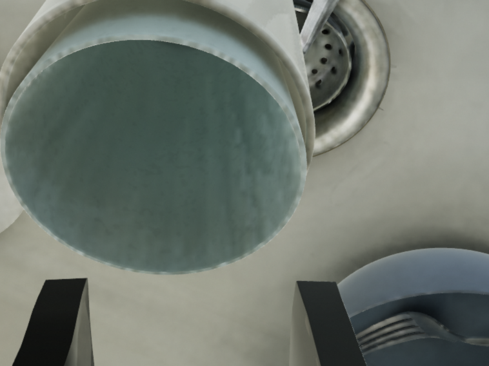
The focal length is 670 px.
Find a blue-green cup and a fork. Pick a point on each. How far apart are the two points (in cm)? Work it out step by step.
Blue-green cup: at (195, 113), depth ≈ 27.4 cm
Fork: at (427, 326), depth ≈ 41.2 cm
Difference in the image plane ≈ 18.4 cm
Depth difference = 41.2 - 27.4 = 13.8 cm
Distance = √(difference in the image plane² + depth difference²) = √(18.4² + 13.8²) = 23.0 cm
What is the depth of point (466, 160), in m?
0.362
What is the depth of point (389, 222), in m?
0.392
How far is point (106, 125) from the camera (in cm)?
25.6
